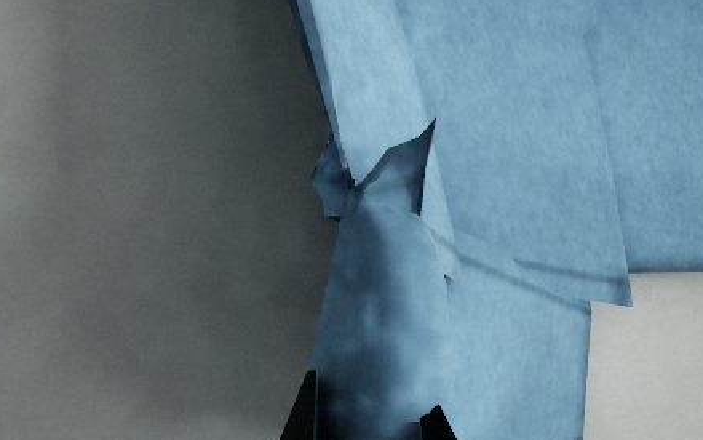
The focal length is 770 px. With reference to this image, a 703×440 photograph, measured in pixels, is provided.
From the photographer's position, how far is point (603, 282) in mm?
199

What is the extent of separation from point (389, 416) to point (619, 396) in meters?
0.154

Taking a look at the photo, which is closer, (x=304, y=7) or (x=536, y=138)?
(x=304, y=7)

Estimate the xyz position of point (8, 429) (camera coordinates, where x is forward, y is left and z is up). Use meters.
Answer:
(0.138, 0.062, -0.038)

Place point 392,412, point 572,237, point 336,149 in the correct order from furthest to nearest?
point 572,237, point 336,149, point 392,412

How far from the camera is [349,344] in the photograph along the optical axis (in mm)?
91

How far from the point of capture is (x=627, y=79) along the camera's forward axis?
0.753 ft

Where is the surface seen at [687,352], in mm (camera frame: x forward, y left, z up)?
(237, -103, -41)

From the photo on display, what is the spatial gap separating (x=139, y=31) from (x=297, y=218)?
5.3 cm

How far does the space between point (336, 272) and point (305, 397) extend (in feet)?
0.058

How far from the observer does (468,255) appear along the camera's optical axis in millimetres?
166

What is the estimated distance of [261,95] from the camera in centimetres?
17.4

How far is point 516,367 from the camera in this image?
177 millimetres

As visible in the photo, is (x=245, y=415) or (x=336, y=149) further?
(x=245, y=415)

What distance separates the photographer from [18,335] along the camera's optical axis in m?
0.141

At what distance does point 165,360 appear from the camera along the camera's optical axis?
0.154 m

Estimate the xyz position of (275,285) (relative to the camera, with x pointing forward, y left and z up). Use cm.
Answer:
(16.9, 1.7, -1.4)

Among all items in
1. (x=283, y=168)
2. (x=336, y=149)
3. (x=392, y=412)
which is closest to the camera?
(x=392, y=412)

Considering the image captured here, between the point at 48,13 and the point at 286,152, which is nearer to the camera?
the point at 48,13

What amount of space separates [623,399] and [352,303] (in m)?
0.154

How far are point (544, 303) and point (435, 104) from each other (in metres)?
0.054

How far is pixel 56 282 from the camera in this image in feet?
0.477
